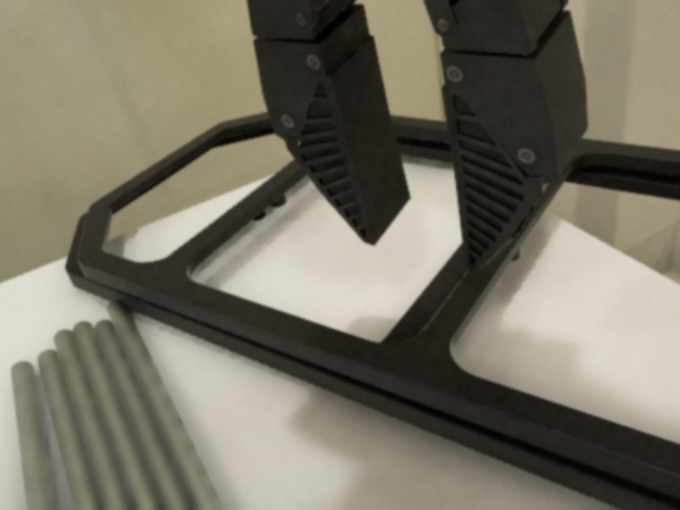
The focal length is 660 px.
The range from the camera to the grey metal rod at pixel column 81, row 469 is 23.3 centimetres.
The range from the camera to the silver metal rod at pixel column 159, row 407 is 25.1 centimetres.
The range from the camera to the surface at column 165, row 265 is 29.9 centimetres.
